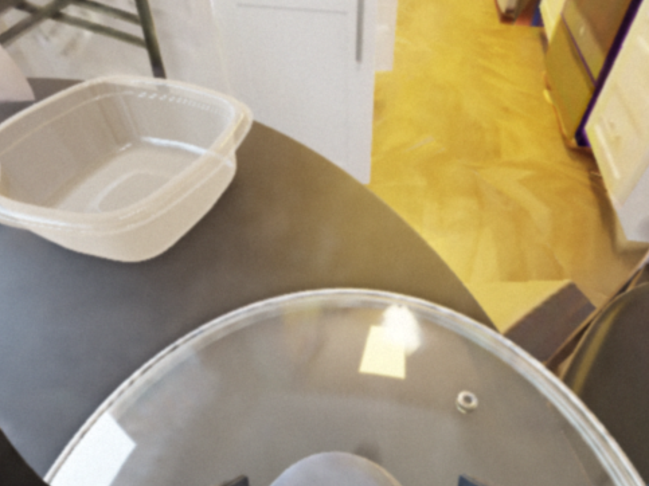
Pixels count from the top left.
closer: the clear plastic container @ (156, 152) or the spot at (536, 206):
the clear plastic container @ (156, 152)
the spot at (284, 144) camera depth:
38.3 centimetres
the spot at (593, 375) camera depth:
49.1 centimetres
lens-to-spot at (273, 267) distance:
27.9 centimetres
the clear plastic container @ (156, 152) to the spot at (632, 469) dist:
40.0 centimetres
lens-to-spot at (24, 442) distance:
20.9 centimetres
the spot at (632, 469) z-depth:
16.7 centimetres
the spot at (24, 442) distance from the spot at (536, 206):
149.7 centimetres
